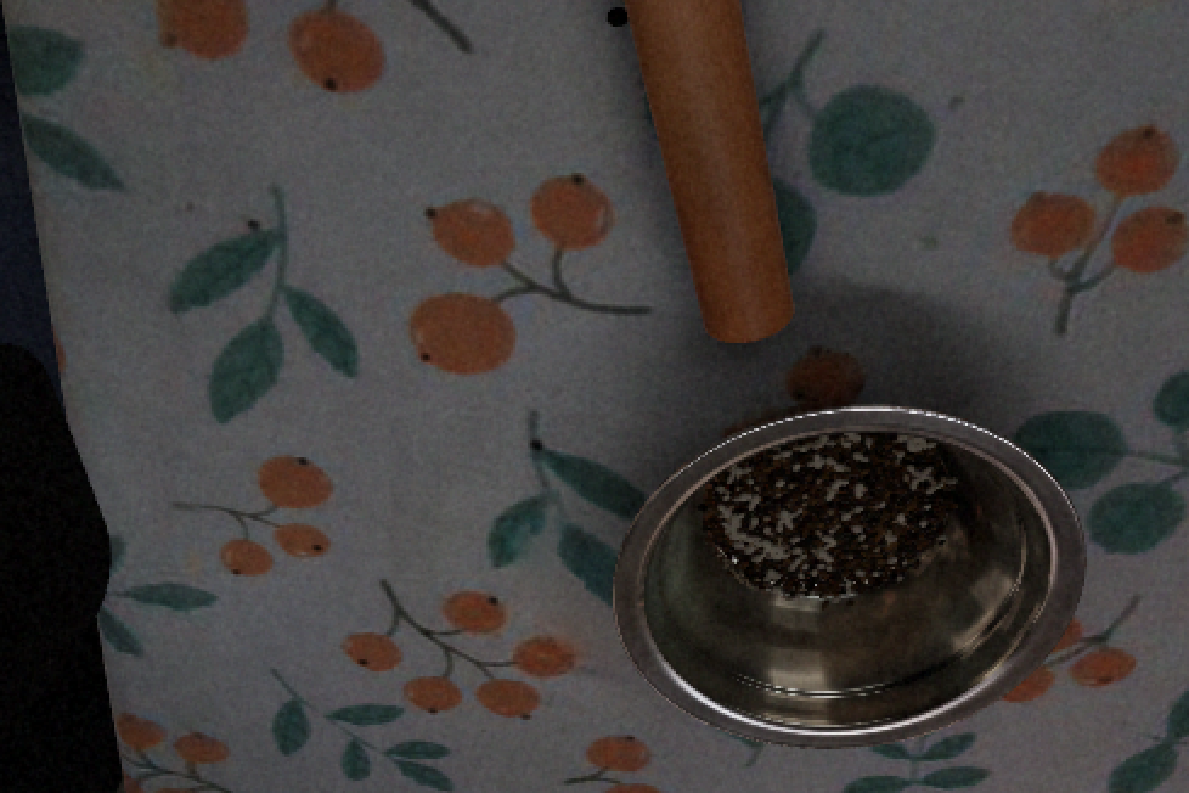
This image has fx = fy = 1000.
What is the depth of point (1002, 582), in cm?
30.6
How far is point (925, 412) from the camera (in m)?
0.254
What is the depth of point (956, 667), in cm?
31.6
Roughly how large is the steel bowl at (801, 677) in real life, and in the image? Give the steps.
Real span ≈ 13.4 cm
Opposite edges: (613, 574), (1084, 574)
Apparent span = 1084 − 613 = 471 px
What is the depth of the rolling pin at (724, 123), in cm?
24.0
